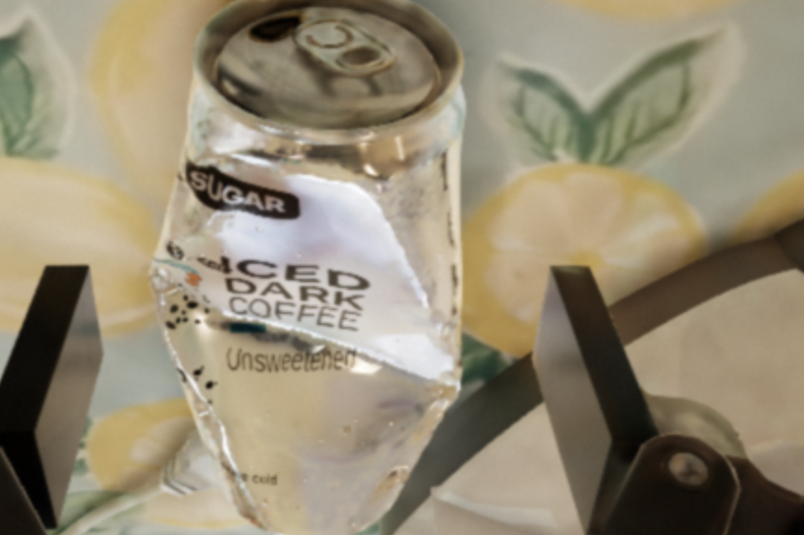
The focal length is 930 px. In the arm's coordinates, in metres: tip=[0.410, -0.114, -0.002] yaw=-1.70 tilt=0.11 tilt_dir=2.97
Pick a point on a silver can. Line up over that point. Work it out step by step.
Silver can: at (309, 327)
Going straight down, the gripper lands at: (319, 205)
Offset right in the image ~ -0.002 m
Offset up in the image ~ -0.060 m
Image right, in the arm's axes = (cos(yaw), sin(yaw)) = (cos(-1.70), sin(-1.70)) = (-0.129, -0.992)
Image up, in the arm's axes = (-sin(yaw), cos(yaw)) = (0.992, -0.129)
Move = offset right * image right + offset up * image up = -0.002 * (-0.129, -0.992) + (-0.060) * (0.992, -0.129) = (-0.059, 0.010) m
Goal = tip + move = (0.410, -0.114) + (-0.059, 0.010) = (0.351, -0.104) m
Distance to move = sqrt((-0.059)**2 + 0.010**2) = 0.060 m
Lined up before the move (within 0.02 m)? 0.060 >= 0.02, so no
